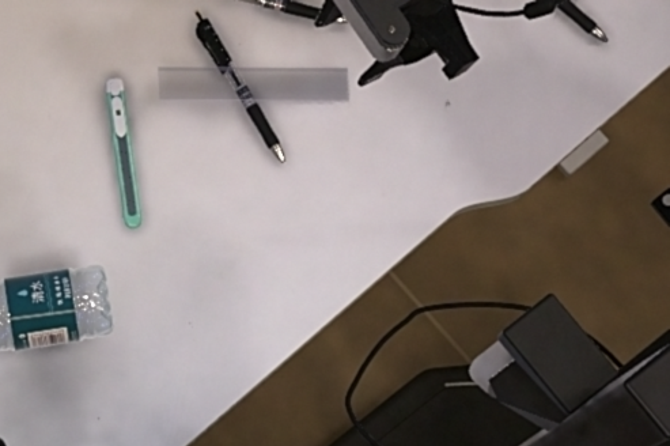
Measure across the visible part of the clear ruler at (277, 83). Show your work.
Physical size ≈ 15.9 cm
Endpoints: (159, 83), (347, 83)
Size in pixels = 347 - 159 = 188 px
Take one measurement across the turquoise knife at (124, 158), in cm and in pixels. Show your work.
Physical size ≈ 12.6 cm
Endpoints: (113, 78), (134, 228)
Size in pixels = sqrt((134 - 113)^2 + (228 - 78)^2) = 151 px
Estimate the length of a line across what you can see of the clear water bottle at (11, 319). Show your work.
Physical size ≈ 5.9 cm
Endpoints: (5, 277), (17, 350)
Size in pixels = sqrt((17 - 5)^2 + (350 - 277)^2) = 74 px
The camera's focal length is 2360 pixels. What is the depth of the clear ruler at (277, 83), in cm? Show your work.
Distance = focal length * physical size / size in pixels = 2360 * 15.9 / 188 = 199.6 cm
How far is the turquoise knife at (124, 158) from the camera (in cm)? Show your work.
Distance = focal length * physical size / size in pixels = 2360 * 12.6 / 151 = 196.9 cm
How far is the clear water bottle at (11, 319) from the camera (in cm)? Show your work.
Distance = focal length * physical size / size in pixels = 2360 * 5.9 / 74 = 188.2 cm
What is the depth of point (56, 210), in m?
1.95
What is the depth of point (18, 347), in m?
1.90
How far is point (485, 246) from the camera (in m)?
2.71
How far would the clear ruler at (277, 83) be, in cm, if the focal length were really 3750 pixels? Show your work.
Distance = focal length * physical size / size in pixels = 3750 * 15.9 / 188 = 317.2 cm
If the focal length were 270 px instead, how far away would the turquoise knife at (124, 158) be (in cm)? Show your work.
Distance = focal length * physical size / size in pixels = 270 * 12.6 / 151 = 22.5 cm
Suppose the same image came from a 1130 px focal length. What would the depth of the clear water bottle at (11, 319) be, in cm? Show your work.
Distance = focal length * physical size / size in pixels = 1130 * 5.9 / 74 = 90.1 cm
